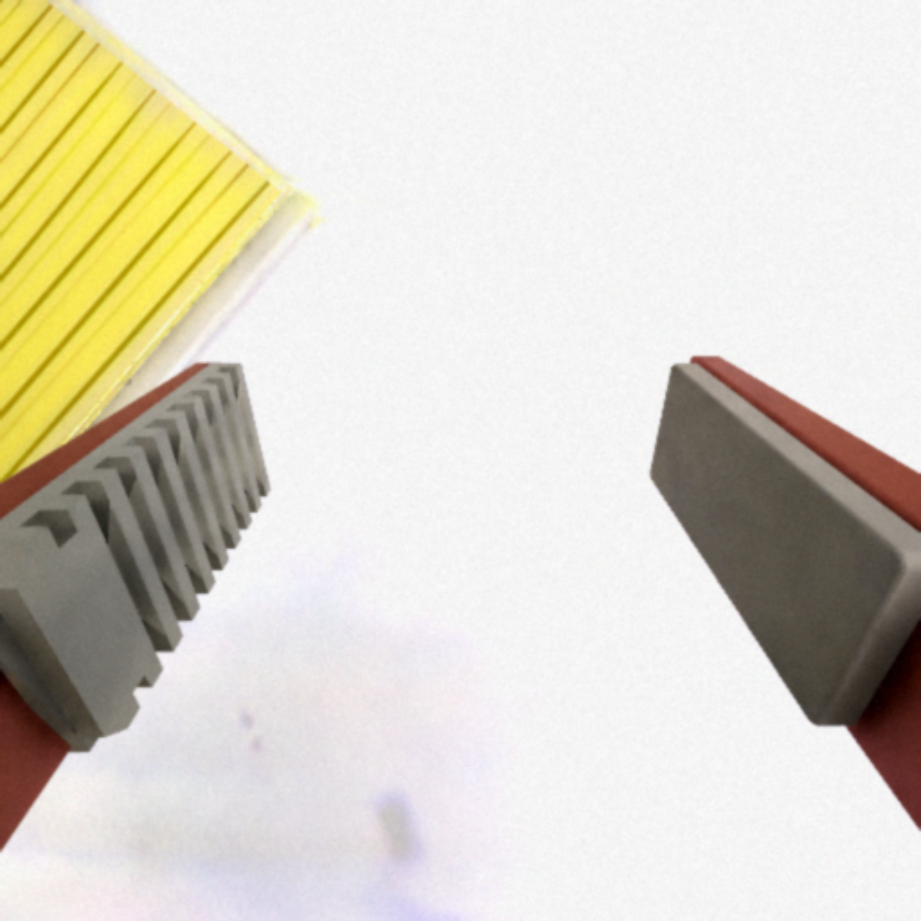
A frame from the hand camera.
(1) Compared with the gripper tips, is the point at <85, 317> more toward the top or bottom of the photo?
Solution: top
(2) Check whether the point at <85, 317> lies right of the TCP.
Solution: no
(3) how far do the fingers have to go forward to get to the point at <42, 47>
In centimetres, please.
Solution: about 27.6 centimetres
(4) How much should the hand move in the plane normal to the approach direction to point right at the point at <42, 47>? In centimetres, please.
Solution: left by 22.0 centimetres and up by 9.3 centimetres
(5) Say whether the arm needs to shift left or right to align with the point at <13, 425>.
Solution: left
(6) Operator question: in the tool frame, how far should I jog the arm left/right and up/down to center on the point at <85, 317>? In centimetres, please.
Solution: left by 18.8 centimetres and down by 2.9 centimetres
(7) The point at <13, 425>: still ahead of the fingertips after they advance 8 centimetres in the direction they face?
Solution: yes
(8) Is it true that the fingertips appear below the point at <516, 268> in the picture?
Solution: yes
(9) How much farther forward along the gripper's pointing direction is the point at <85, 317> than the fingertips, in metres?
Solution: about 0.192 metres
